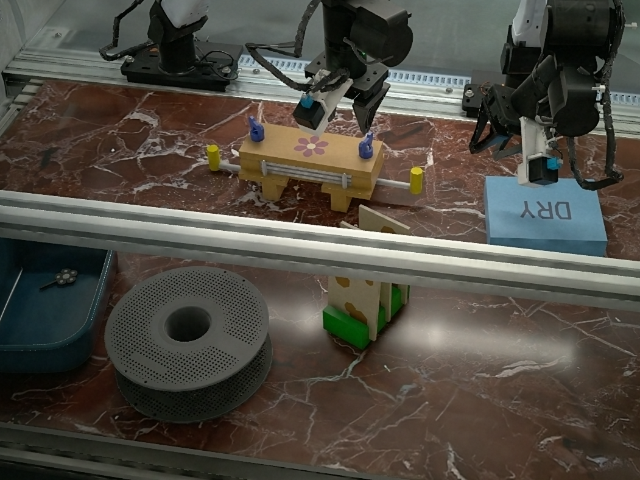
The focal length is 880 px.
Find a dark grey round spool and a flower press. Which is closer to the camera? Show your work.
Dark grey round spool: pixel (167, 336), depth ≈ 107.1 cm
Flower press: pixel (338, 197), depth ≈ 131.8 cm
Comparison: 107.1 < 131.8
Closer: dark grey round spool
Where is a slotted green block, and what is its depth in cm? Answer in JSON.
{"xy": [335, 319], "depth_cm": 114.1}
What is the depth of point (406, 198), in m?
1.365
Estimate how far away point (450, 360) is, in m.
1.138
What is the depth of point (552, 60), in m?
1.127
